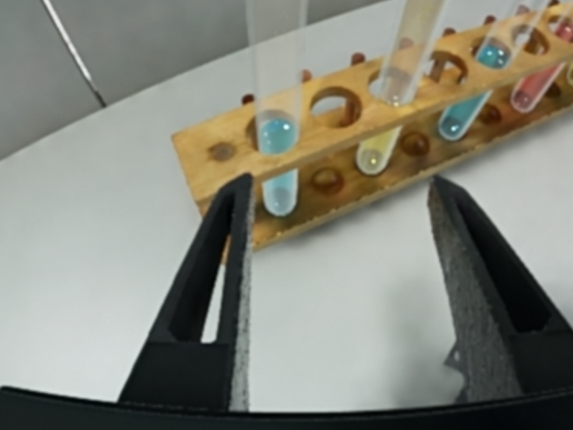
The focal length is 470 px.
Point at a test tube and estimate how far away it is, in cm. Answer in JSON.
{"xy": [271, 19], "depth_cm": 12.1}
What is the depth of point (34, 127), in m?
0.286
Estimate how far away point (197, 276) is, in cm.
8.8
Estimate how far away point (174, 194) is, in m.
0.275
